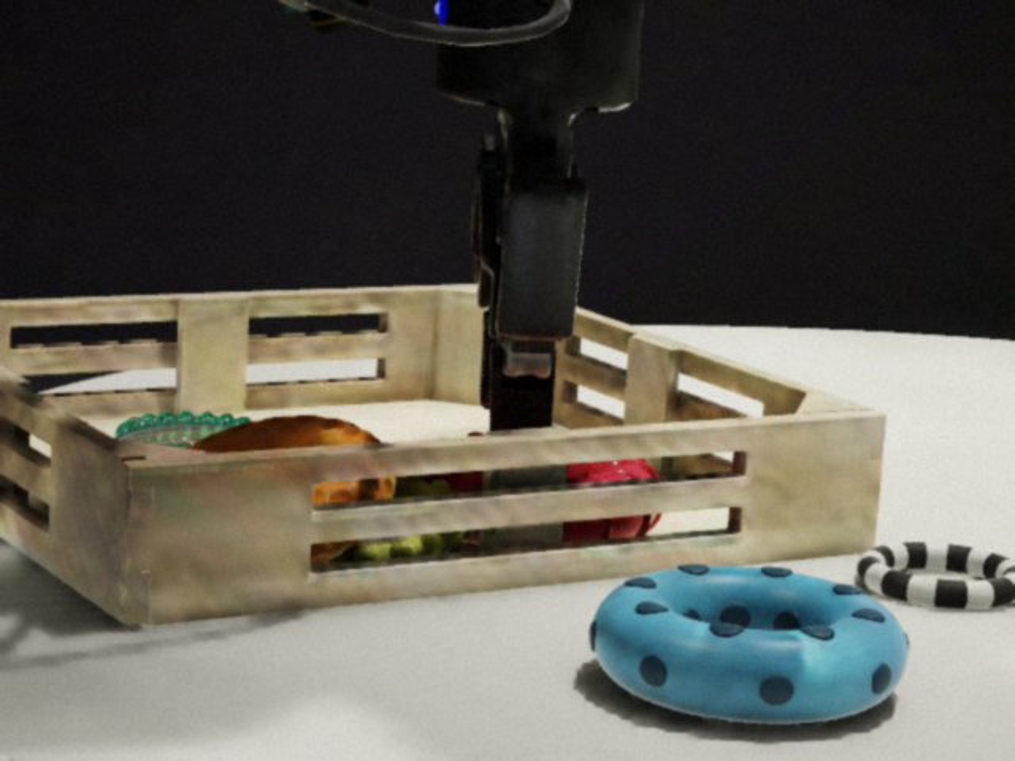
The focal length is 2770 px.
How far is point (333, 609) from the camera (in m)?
0.918
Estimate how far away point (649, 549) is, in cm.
98.0
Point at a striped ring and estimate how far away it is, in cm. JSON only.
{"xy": [958, 558], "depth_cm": 100.9}
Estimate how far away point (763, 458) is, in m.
0.998
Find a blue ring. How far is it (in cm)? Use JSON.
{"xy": [793, 668], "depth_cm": 81.2}
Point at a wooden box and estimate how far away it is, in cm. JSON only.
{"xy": [127, 527], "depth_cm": 87.5}
